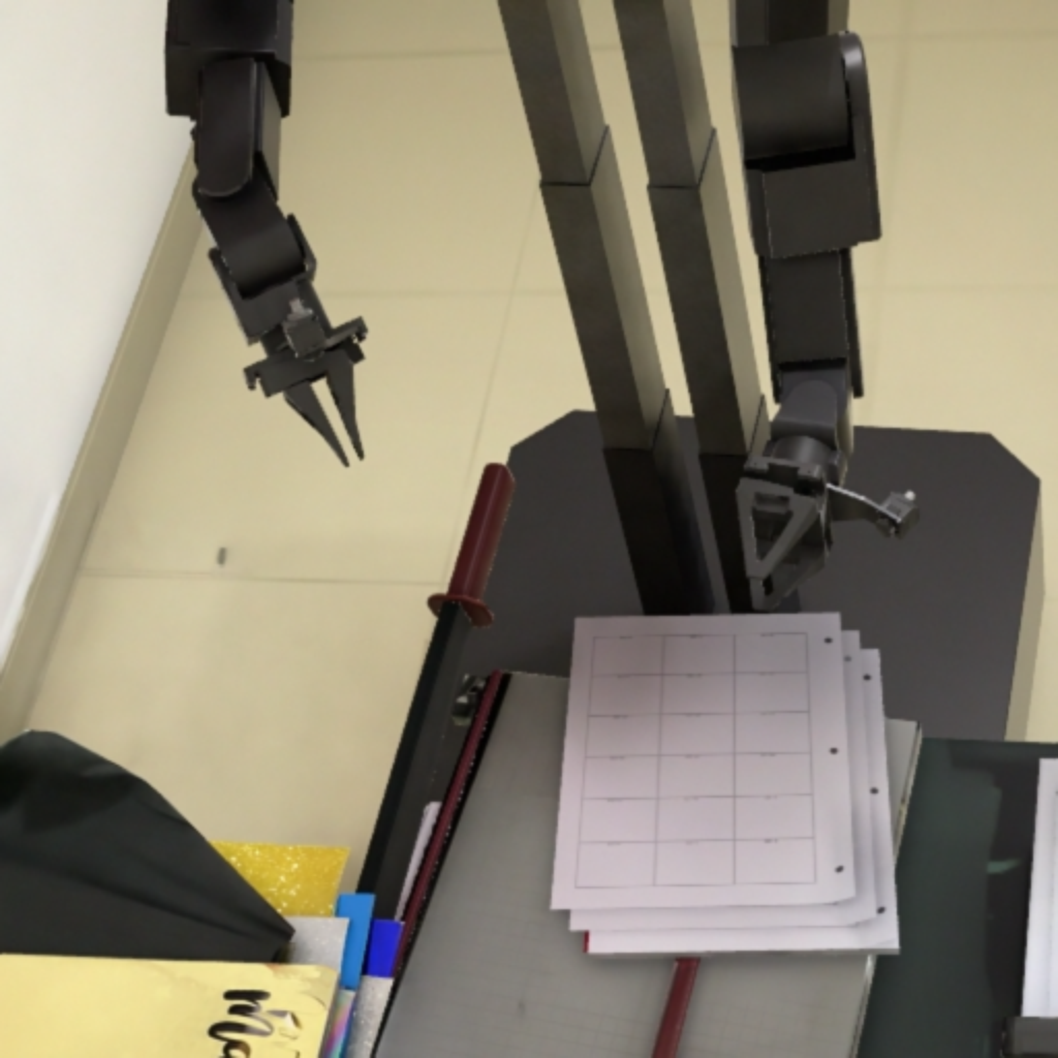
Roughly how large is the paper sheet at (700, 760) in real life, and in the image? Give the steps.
Actual size ≈ 22.0 cm
Edges: (562, 763), (847, 758)
Size in pixels = √((847 − 562)² + (763 − 758)²) = 285 px
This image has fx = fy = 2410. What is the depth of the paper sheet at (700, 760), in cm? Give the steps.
Depth = focal length × actual size / size in pixels = 2410 × 22.0 / 285 = 186.0 cm
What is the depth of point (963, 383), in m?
3.057
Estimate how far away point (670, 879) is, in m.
1.786
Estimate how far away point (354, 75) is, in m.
3.664
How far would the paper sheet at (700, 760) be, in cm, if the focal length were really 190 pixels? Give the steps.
Depth = focal length × actual size / size in pixels = 190 × 22.0 / 285 = 14.7 cm
